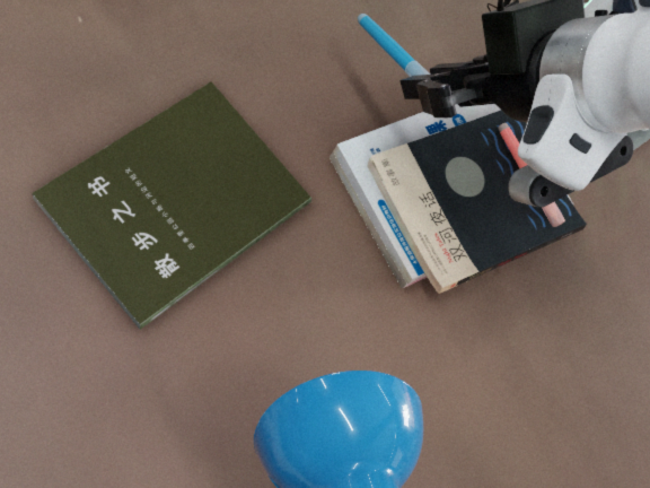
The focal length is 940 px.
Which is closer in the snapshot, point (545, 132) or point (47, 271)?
point (545, 132)

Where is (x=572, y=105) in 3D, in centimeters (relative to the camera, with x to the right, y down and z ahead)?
(18.4, -10.3, 70.1)

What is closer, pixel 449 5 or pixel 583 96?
pixel 583 96

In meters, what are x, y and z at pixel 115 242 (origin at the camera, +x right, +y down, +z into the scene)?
(-0.210, -0.002, 0.933)

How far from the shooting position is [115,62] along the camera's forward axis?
1.018 metres

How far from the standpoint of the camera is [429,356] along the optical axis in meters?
1.009

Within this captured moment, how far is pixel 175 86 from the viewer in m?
1.031

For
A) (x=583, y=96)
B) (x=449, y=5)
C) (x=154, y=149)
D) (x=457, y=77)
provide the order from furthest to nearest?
1. (x=449, y=5)
2. (x=154, y=149)
3. (x=457, y=77)
4. (x=583, y=96)

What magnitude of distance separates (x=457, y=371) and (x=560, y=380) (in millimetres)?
125

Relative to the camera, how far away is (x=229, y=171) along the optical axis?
1002mm

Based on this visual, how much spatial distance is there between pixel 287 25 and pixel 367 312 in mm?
359

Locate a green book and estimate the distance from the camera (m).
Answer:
(213, 202), 0.983 m

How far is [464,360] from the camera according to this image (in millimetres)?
1020

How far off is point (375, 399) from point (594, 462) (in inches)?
20.90

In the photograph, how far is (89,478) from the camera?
0.855 metres

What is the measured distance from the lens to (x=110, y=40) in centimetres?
102.6

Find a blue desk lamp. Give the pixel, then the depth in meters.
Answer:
[375,442], 0.577 meters

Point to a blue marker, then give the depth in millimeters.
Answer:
(368, 23), 965 millimeters

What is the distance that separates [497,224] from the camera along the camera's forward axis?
103.9cm

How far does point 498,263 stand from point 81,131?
46.6 centimetres
